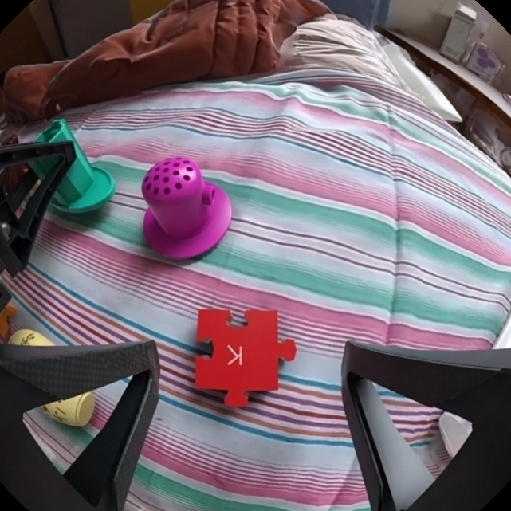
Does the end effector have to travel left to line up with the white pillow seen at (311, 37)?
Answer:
No.
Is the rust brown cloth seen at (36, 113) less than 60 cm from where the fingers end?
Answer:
Yes.
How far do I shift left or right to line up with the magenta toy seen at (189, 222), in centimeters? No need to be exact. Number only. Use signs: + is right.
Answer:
-3
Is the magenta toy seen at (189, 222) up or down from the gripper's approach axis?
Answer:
up
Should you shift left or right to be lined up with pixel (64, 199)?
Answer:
left
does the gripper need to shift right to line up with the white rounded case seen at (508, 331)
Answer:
Yes.
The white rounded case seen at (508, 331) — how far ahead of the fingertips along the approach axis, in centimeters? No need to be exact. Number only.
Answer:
1
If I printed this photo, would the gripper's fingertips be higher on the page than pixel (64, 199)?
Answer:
No.
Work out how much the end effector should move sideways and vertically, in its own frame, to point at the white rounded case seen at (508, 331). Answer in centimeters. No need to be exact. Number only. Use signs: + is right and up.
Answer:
(18, -2)
